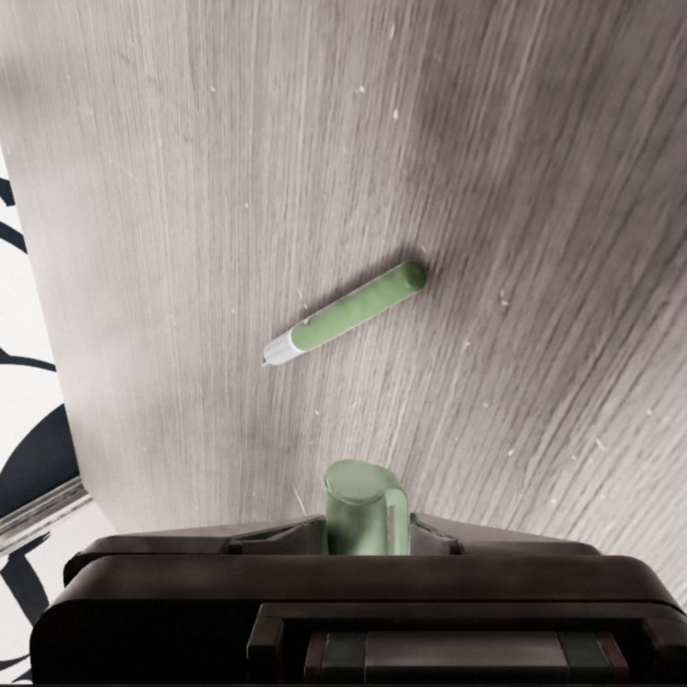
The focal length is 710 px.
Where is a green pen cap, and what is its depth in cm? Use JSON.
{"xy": [355, 524], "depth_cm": 14.2}
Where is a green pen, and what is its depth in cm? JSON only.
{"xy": [365, 299], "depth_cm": 23.1}
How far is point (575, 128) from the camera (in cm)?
16.0
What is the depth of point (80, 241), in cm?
45.0
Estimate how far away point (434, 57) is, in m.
0.18
